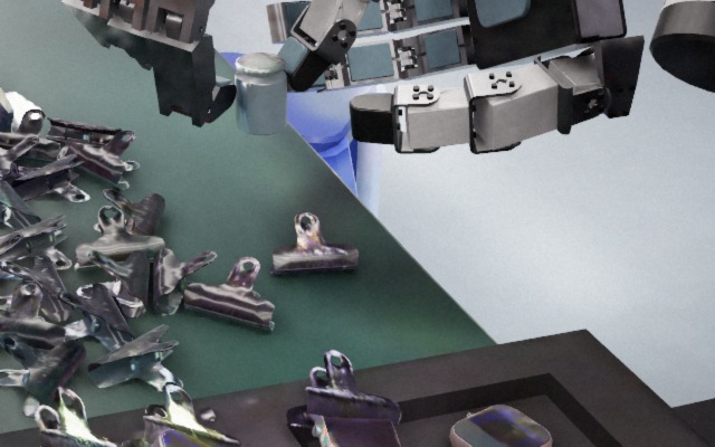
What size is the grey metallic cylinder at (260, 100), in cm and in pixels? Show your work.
True size ≈ 4.8 cm
Edges: (260, 52), (260, 135)
Size in the image = 135 - 52 = 83 px
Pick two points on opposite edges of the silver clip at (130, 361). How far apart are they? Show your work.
True size ≈ 4.2 cm
Edges: (87, 366), (165, 358)
Size in the image = √((165 - 87)² + (366 - 358)²) = 78 px
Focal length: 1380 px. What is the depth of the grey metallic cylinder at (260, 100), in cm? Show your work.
Distance from the camera = focal length × true size / size in the image = 1380 × 4.8 / 83 = 79.8 cm
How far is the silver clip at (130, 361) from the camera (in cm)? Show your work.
Distance from the camera = focal length × true size / size in the image = 1380 × 4.2 / 78 = 74.3 cm
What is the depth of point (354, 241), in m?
0.895
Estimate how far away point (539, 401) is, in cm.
72.3
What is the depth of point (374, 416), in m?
0.660
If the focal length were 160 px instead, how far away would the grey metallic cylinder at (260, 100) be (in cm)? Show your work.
Distance from the camera = focal length × true size / size in the image = 160 × 4.8 / 83 = 9.3 cm
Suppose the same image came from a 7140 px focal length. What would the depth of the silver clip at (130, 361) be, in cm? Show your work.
Distance from the camera = focal length × true size / size in the image = 7140 × 4.2 / 78 = 384.5 cm
